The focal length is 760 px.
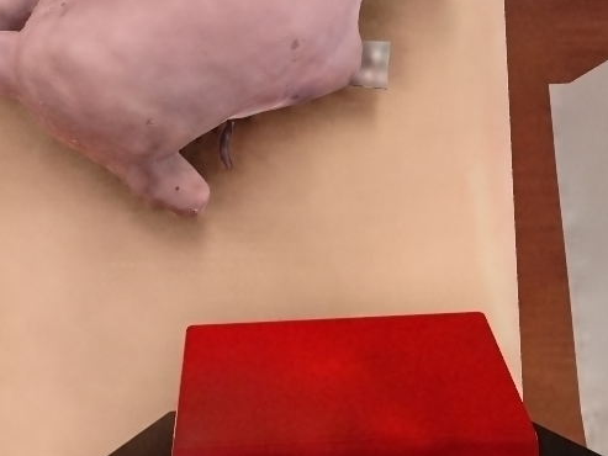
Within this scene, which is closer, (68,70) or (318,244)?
(68,70)

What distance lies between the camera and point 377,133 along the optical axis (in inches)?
5.30

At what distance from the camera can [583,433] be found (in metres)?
0.242

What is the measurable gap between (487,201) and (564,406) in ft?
0.433

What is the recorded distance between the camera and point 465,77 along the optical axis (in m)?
0.135

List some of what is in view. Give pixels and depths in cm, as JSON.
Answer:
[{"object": "pink toy", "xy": [233, 20], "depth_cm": 10.2}]

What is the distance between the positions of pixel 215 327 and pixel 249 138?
0.047 m

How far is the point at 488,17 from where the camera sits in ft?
0.445

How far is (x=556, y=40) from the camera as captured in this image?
9.53 inches

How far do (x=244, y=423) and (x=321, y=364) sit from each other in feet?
0.042

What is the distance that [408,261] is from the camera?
135 millimetres

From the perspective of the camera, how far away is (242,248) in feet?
0.438

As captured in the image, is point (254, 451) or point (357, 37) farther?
point (357, 37)

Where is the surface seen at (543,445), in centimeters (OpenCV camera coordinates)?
(2.9, 2.6, 9.2)

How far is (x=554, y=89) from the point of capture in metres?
0.242

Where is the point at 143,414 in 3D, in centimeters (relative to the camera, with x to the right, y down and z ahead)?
(-2.8, 3.3, 13.3)

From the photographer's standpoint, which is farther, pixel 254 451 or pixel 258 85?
pixel 258 85

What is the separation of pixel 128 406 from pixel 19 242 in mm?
35
